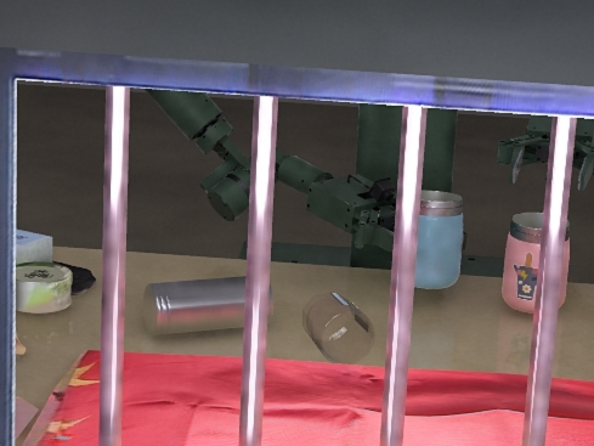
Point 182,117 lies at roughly 2.6 metres from the camera.
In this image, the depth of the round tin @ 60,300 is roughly 2.3 metres.
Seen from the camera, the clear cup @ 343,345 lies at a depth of 2.3 metres.
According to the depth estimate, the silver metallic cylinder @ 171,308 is 2.3 metres from the camera.
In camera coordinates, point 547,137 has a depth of 2.5 metres.
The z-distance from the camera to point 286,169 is 2.6 metres.
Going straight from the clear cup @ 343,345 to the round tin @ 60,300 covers 0.4 metres.
